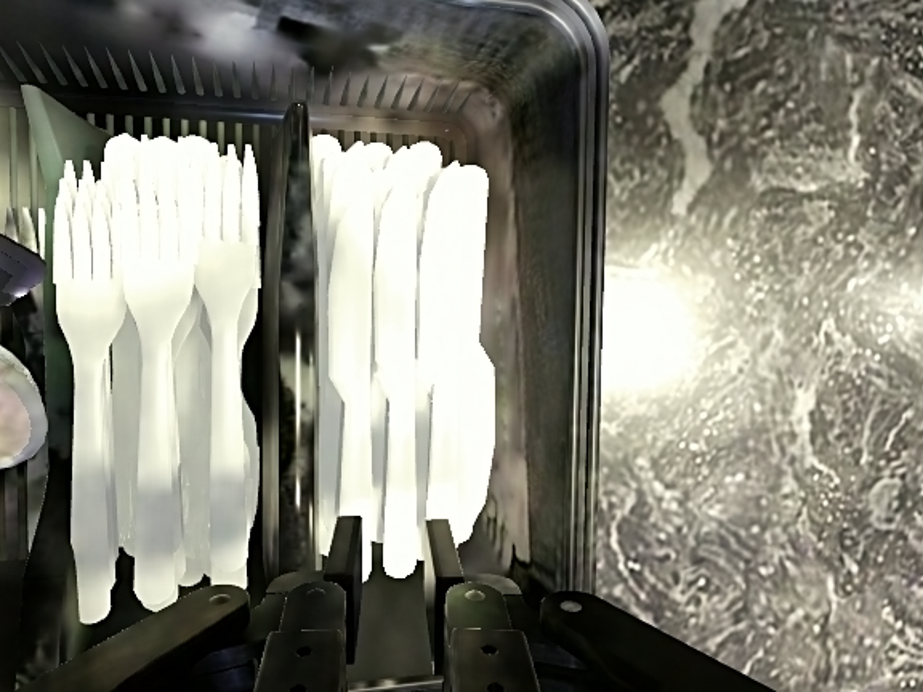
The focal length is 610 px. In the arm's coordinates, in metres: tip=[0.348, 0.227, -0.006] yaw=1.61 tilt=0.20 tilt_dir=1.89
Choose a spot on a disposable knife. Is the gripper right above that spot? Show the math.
Disposable knife: pixel (358, 212)
Going straight down, the gripper lands at: (361, 488)
Error right in the picture ≈ -0.001 m
Error up in the picture ≈ 0.101 m
Picture right, in the arm's axes = (cos(yaw), sin(yaw)) = (cos(1.61), sin(1.61)) = (-0.039, 0.999)
Picture up, in the arm's axes = (-sin(yaw), cos(yaw)) = (-0.999, -0.039)
Move = error right · picture right + error up · picture up = -0.001 · (-0.039, 0.999) + 0.101 · (-0.999, -0.039) = (-0.101, -0.005) m
Goal = tip + move = (0.348, 0.227) + (-0.101, -0.005) = (0.247, 0.222) m
Distance to move = √((-0.101)² + (-0.005)²) = 0.101 m
Lined up (within 0.02 m)? 0.101 ≥ 0.02, so no
